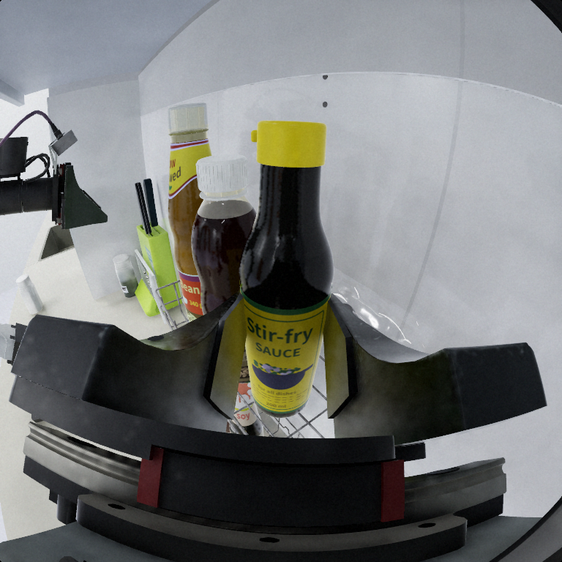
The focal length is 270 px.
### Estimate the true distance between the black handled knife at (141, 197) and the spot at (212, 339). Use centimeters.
58.8 centimeters.

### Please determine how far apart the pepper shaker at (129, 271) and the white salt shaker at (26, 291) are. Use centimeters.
37.7 centimeters.

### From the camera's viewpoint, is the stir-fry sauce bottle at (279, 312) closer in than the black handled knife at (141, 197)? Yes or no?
Yes.

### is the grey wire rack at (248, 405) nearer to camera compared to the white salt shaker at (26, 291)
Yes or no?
Yes.

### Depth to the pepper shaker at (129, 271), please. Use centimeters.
68.8 centimeters.

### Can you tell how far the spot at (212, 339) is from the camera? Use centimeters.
8.8 centimeters.

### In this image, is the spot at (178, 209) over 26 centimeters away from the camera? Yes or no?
No.

